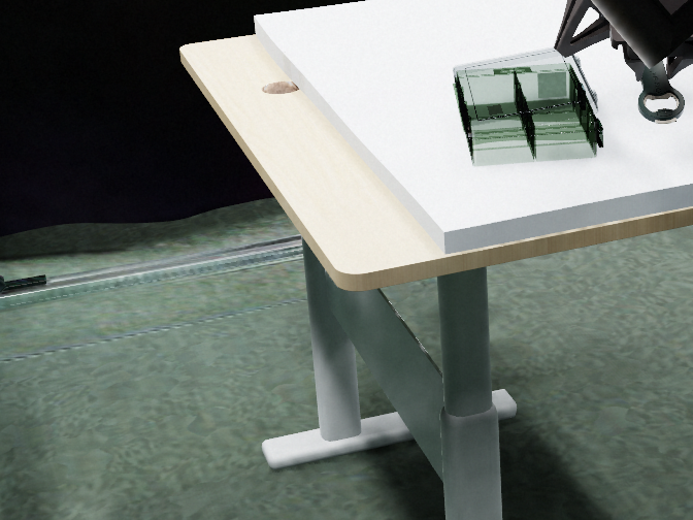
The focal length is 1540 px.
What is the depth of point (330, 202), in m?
1.544
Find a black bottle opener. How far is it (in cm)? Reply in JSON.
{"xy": [657, 78], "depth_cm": 152.6}
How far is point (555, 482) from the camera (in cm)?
215.3
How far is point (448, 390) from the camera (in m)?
1.585
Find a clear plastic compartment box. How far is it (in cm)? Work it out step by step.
Pixel: (518, 96)
Edge pixels: (462, 123), (598, 97)
Apparent span = √((598 - 462)² + (123 - 97)²) = 138 px
Real span ≈ 13.8 cm
Depth = focal length × real span / apparent span = 1540 × 13.8 / 138 = 154.0 cm
